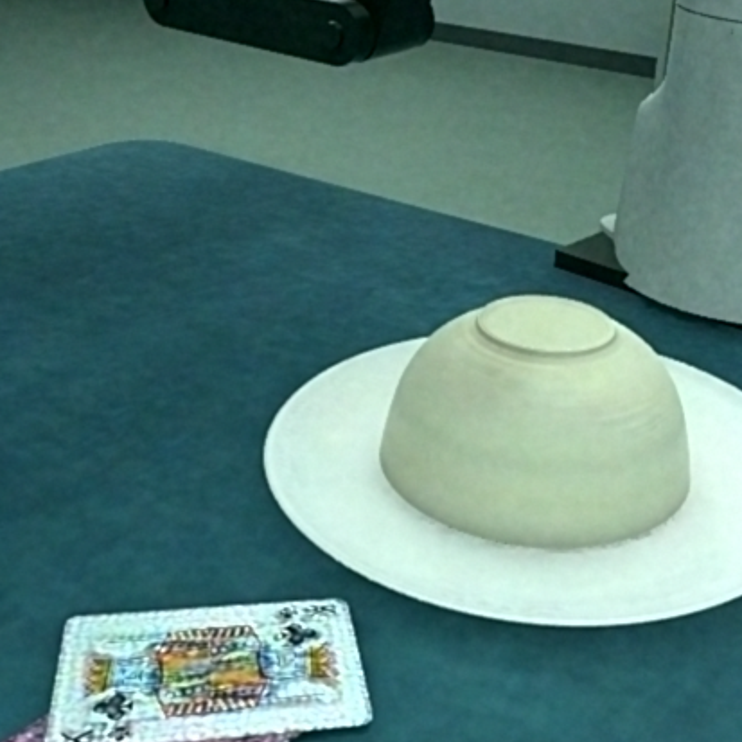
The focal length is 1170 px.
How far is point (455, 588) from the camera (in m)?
0.357
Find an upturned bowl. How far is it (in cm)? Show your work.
Location: (572, 397)
Edges: (384, 422), (686, 422)
Apparent size = 686 - 384 = 302 px
Real size: about 10.6 cm
Depth = focal length * real size / apparent size = 1170 * 10.6 / 302 = 41.1 cm
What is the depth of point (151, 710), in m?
0.320
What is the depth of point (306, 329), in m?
0.560
